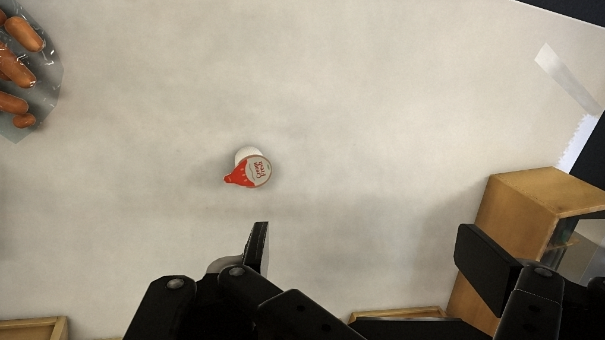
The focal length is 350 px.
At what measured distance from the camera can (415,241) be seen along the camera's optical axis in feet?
1.564

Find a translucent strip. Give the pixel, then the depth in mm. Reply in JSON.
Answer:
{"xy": [565, 74], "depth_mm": 418}

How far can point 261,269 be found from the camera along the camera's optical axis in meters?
0.123

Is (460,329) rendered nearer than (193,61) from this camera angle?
Yes

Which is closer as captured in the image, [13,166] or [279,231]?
[13,166]

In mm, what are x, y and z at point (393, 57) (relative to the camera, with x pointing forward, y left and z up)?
(342, -90, 111)

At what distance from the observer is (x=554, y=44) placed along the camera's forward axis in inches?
15.62

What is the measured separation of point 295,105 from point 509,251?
1.111 feet

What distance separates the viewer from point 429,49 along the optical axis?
35.0cm

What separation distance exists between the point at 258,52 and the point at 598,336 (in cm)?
27.9

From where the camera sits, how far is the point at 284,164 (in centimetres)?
35.8

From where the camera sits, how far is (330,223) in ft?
1.357

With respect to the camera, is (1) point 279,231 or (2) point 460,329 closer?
(2) point 460,329

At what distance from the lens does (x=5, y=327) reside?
33.4 cm

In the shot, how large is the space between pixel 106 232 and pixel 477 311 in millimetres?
502

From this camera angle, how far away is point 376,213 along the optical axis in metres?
0.430

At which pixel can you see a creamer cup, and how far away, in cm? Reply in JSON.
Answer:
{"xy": [249, 175], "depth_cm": 31.8}

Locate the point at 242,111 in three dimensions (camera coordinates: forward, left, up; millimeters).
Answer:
(319, 55, 54)
